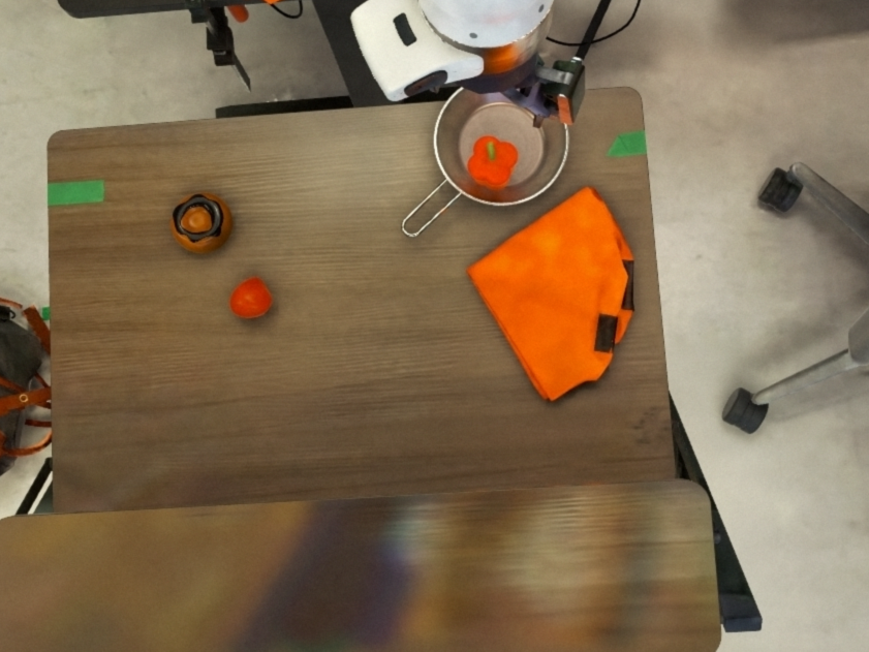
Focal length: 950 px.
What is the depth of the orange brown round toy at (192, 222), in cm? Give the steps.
Real size ~ 6.2 cm
Opposite edges: (170, 222), (232, 222)
Size in the image = 232 - 170 = 62 px
Distance from the camera = focal length * real size / size in the image = 950 * 6.2 / 62 = 95.0 cm
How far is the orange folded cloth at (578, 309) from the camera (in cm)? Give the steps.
Real size ~ 15.8 cm
Opposite edges: (529, 226), (609, 361)
Size in the image = sqrt((609 - 529)**2 + (361 - 226)**2) = 157 px
Distance from the camera = focal length * real size / size in the image = 950 * 15.8 / 157 = 95.6 cm
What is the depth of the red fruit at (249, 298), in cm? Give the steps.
Real size ~ 4.2 cm
Opposite edges: (231, 308), (268, 290)
Size in the image = sqrt((268 - 231)**2 + (308 - 290)**2) = 41 px
Distance from the camera = focal length * real size / size in the image = 950 * 4.2 / 41 = 97.3 cm
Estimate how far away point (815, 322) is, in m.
1.62
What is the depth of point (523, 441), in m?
0.95
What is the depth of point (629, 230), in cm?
97.2
